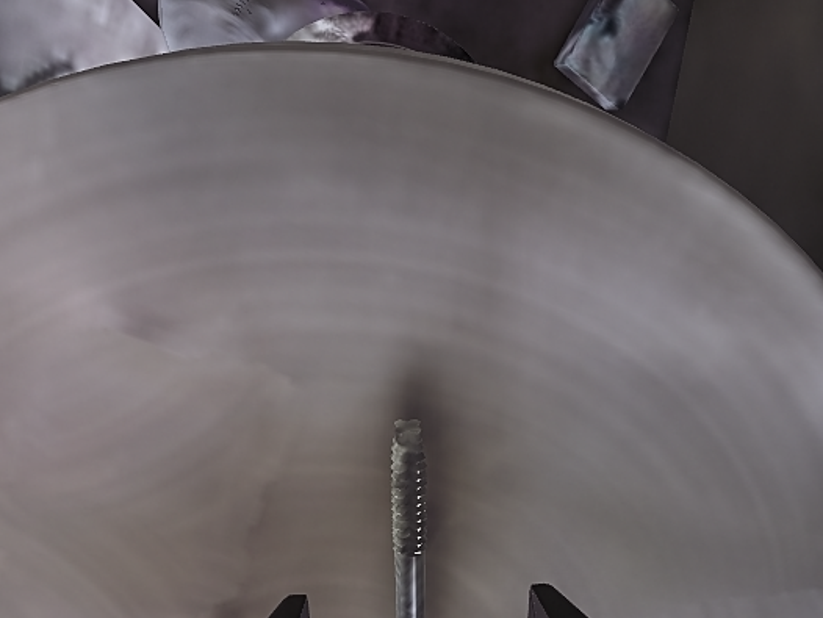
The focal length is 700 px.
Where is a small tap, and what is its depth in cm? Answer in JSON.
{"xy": [404, 504], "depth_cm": 11.2}
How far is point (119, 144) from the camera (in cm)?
9.5
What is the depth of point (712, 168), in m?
0.598
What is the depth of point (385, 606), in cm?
12.9
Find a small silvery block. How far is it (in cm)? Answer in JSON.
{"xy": [598, 44], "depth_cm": 64.2}
